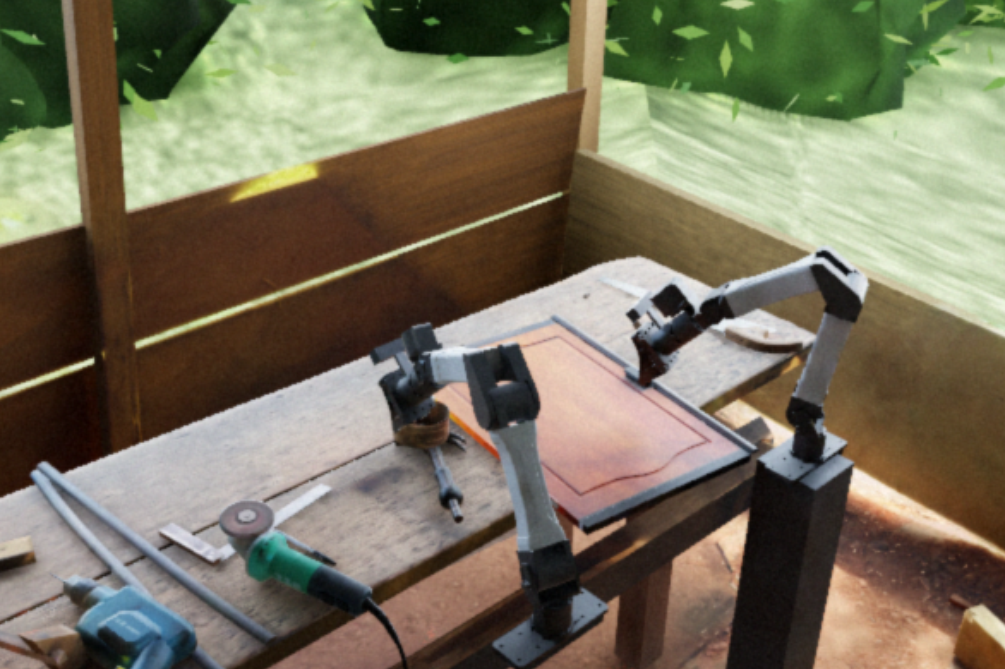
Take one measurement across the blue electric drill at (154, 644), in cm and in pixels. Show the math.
Physical size ≈ 16.2 cm
Endpoints: (85, 651), (196, 641)
Size in the image = √((196 − 85)² + (651 − 641)²) = 111 px
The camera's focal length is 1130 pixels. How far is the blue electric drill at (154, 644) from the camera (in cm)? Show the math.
Depth = focal length × physical size / size in the image = 1130 × 16.2 / 111 = 164.9 cm
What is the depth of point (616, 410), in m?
2.380
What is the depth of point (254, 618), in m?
1.815
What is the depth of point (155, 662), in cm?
165.3
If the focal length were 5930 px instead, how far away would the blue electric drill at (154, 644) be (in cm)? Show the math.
Depth = focal length × physical size / size in the image = 5930 × 16.2 / 111 = 865.5 cm
